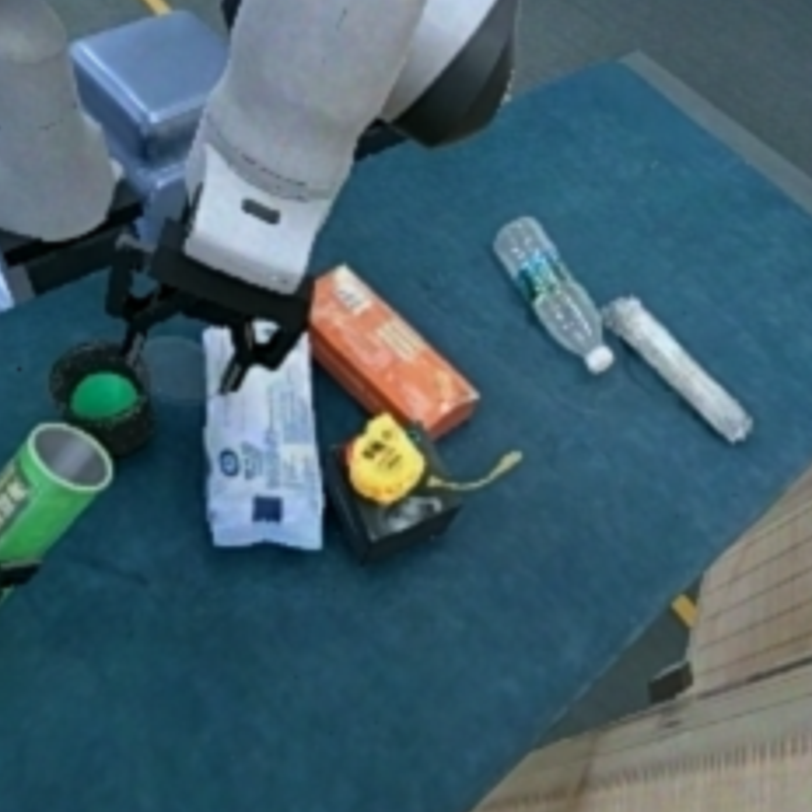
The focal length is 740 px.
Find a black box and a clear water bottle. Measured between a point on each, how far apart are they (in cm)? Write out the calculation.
Black box: at (418, 505), depth ≈ 71.5 cm
Clear water bottle: at (533, 267), depth ≈ 93.3 cm
Offset across the image ≈ 31.3 cm
Depth offset = 93.3 - 71.5 = 21.8 cm
Distance = √(offset across the image² + depth offset²) = √(31.3² + 21.8²) = 38.1 cm
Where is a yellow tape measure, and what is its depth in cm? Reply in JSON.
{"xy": [386, 470], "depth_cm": 68.8}
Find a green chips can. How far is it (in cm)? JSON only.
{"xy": [50, 502], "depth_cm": 53.7}
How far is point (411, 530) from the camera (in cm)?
71.5
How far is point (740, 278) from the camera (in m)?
1.083
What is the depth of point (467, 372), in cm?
90.0
